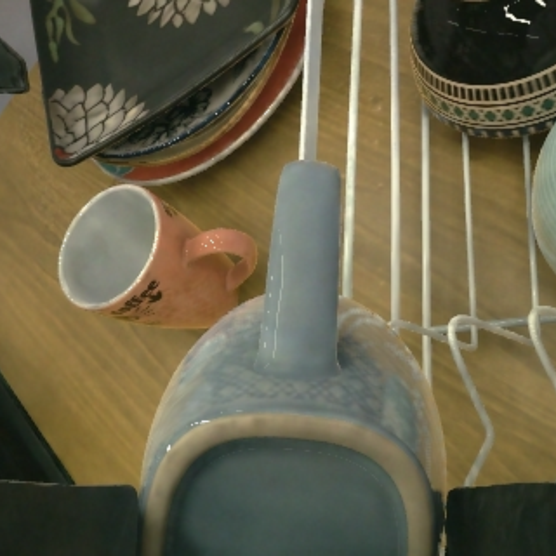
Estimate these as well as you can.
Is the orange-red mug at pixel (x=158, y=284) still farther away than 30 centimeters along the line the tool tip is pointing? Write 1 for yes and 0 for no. 0
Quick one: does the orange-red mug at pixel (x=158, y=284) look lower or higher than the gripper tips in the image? higher
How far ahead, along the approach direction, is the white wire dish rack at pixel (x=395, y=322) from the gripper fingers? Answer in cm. 12.8
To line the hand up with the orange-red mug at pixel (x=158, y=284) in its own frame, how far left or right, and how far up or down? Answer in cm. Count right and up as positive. [-7.3, -5.4]
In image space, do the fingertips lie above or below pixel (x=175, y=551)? above
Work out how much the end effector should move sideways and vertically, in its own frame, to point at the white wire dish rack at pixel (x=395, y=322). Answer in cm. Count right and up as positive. [3.4, -3.6]
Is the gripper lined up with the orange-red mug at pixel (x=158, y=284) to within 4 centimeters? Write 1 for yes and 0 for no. 0
